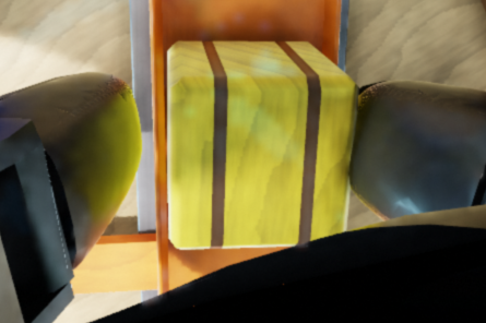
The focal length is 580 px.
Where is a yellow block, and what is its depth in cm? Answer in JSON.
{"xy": [247, 145], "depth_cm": 8.8}
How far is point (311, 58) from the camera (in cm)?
9.9
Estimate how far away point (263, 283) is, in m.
0.019
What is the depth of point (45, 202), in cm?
7.2
